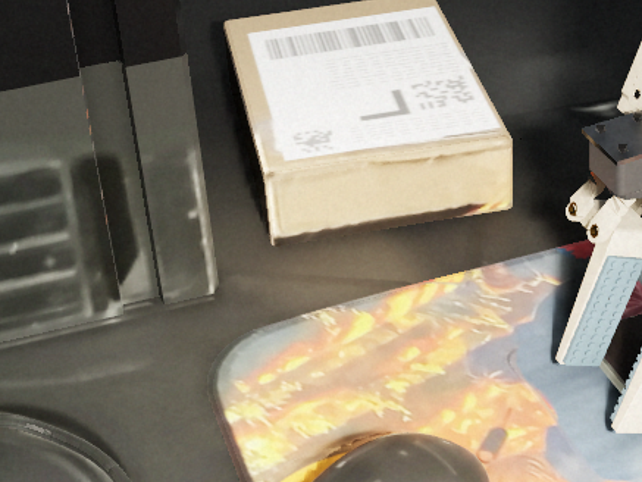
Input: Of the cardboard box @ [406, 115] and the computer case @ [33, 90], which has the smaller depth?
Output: computer case
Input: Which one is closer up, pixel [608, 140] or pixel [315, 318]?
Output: pixel [608, 140]
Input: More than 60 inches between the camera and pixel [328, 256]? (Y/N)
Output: N
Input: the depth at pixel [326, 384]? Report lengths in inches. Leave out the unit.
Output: 26
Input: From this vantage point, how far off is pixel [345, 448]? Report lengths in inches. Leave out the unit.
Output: 25
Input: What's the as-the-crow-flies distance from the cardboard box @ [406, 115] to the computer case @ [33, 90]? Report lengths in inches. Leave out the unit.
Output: 8
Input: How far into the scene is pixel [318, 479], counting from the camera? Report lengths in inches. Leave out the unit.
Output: 23
